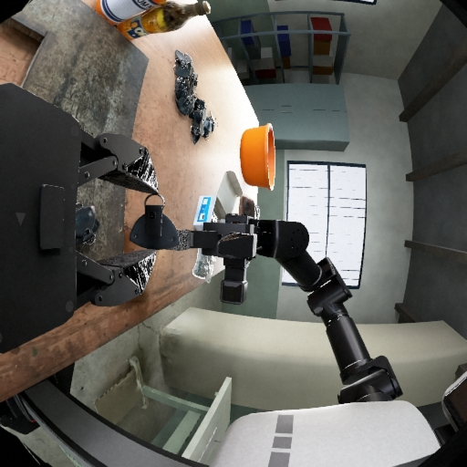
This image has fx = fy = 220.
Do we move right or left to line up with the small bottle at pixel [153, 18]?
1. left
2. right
1

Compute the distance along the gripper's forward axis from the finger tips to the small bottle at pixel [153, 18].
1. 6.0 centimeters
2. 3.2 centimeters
2

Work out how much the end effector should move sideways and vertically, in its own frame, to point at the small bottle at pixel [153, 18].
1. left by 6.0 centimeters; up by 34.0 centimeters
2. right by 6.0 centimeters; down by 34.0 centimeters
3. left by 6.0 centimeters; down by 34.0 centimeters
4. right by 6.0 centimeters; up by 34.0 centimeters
1

